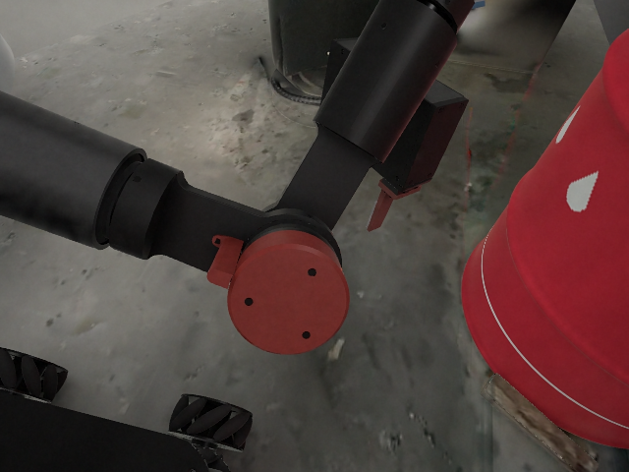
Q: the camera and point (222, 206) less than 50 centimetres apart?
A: Yep.
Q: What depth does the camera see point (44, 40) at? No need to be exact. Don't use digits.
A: One hundred sixty-three centimetres.
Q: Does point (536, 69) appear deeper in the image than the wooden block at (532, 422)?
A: Yep.
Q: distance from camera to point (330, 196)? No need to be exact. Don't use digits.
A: Twenty-seven centimetres.
